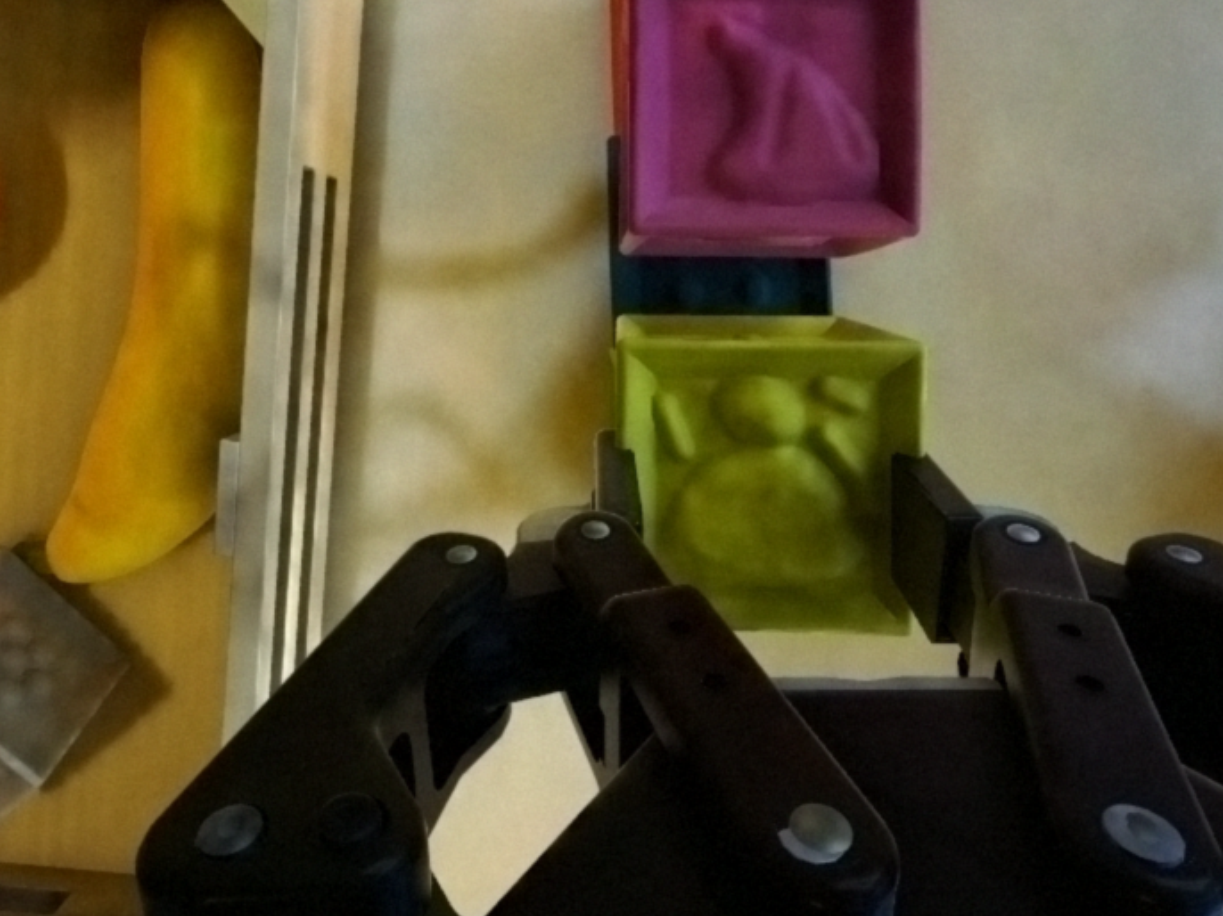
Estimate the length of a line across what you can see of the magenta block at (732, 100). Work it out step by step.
True size: about 5.5 cm
Endpoints: (620, 99), (921, 103)
Size in the image = sqrt((921 - 620)^2 + (103 - 99)^2) = 301 px
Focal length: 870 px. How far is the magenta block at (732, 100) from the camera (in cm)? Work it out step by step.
Distance = focal length * true size / size in the image = 870 * 5.5 / 301 = 15.9 cm
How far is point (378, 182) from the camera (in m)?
0.27
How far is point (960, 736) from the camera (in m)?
0.09
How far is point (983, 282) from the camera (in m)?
0.27
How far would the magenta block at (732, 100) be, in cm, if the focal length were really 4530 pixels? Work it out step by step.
Distance = focal length * true size / size in the image = 4530 * 5.5 / 301 = 82.8 cm
